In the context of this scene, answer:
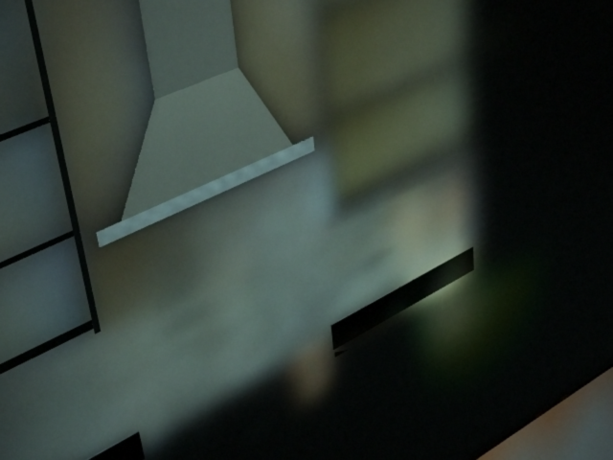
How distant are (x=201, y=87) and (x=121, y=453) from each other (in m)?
1.14

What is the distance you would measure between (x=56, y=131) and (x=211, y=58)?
1.624 feet

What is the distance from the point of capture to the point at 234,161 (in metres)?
3.56

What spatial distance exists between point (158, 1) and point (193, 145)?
1.447ft

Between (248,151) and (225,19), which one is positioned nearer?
(225,19)

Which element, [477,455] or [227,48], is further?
[477,455]

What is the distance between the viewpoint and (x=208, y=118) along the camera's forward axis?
3.45 m

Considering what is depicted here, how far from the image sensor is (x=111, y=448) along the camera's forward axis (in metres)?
3.66

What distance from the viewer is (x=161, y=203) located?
3.45m

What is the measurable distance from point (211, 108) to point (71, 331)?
2.403 ft

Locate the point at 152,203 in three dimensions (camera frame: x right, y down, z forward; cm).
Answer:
(-43.0, -7.4, 343.3)

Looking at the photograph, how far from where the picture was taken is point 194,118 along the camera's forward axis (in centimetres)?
341.7

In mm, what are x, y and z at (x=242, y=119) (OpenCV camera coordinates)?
(-183, -318, 3528)

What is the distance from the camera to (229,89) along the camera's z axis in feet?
11.34

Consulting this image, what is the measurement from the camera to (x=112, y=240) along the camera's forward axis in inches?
133.48

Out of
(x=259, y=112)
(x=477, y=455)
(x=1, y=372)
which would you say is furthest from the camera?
(x=477, y=455)

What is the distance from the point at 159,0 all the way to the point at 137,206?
1.892ft

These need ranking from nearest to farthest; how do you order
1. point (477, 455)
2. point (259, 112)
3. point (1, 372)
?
point (1, 372)
point (259, 112)
point (477, 455)

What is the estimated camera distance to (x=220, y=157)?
352.8cm

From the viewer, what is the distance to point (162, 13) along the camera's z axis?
322.3cm

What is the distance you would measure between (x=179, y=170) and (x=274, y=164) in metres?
0.34

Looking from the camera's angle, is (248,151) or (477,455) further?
(477,455)

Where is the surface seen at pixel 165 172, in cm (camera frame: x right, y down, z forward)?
(-39.4, -15.9, 342.1)
